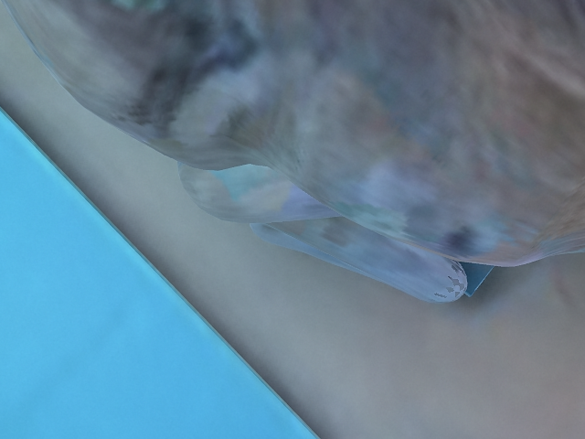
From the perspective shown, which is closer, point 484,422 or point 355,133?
point 355,133

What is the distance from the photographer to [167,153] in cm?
44.9

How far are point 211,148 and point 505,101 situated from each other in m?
0.07

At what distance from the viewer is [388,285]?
519 mm

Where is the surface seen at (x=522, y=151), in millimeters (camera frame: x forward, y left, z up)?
(415, -52, 15)

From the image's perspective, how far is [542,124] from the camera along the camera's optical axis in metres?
0.41

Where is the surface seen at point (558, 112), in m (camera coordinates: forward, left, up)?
(0.415, -0.060, 0.024)

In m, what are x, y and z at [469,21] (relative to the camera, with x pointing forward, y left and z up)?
(0.409, -0.039, 0.044)

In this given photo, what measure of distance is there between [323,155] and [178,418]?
3.96 inches

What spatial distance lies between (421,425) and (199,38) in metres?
0.15

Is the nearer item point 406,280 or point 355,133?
point 355,133

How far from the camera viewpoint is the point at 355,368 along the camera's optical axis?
1.700 ft

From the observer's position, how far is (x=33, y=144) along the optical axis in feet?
1.62

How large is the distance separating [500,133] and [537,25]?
26mm

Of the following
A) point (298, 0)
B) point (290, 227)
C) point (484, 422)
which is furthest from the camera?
point (484, 422)

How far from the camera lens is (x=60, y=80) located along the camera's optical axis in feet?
1.45

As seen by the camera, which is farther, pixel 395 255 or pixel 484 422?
pixel 484 422

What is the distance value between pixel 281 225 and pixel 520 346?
8.5 cm

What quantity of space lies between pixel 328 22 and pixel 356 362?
139 millimetres

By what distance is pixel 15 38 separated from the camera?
0.53 metres

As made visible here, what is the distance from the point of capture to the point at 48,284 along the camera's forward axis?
49.3 cm

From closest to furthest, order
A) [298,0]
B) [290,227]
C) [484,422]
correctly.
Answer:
[298,0], [290,227], [484,422]

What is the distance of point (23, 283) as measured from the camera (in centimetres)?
49.3
